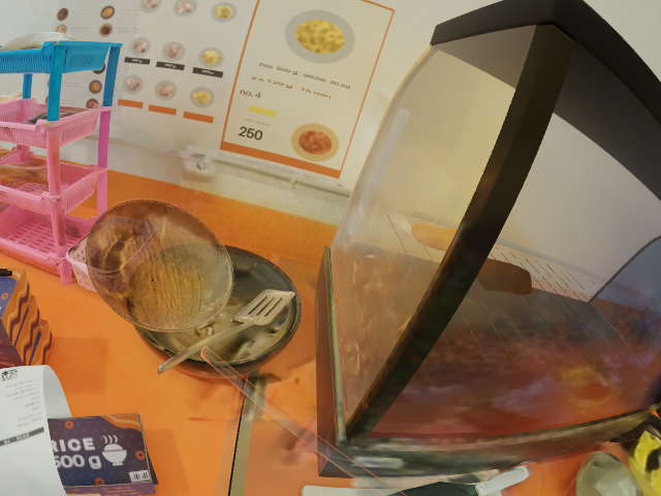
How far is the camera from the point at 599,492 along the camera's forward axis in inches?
14.86

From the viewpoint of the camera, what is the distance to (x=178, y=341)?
1.650 feet

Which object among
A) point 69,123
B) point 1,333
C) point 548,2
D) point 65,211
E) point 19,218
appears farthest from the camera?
point 19,218

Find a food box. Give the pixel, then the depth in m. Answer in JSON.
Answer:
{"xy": [24, 345], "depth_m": 0.295}

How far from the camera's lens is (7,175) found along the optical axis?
43.2cm

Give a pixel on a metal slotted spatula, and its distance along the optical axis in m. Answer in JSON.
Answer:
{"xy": [265, 320], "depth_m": 0.575}

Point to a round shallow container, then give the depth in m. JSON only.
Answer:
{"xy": [133, 253], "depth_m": 0.528}

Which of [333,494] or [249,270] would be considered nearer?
[333,494]

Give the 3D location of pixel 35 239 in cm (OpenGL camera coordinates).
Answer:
(-72.8, 2.2, -56.5)

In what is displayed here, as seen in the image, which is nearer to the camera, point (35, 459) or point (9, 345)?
point (35, 459)

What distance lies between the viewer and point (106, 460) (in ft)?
0.872

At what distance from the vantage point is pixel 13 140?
37.7 cm

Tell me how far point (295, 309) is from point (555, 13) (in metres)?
0.592

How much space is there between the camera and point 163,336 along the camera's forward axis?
1.644ft

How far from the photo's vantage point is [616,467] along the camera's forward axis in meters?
0.375

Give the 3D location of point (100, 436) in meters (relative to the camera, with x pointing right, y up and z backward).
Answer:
(-0.286, -0.235, -0.284)

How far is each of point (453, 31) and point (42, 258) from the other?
80.2cm

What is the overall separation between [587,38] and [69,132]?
0.714 metres

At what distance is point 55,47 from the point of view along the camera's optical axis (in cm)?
30.3

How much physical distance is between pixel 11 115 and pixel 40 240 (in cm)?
31.7
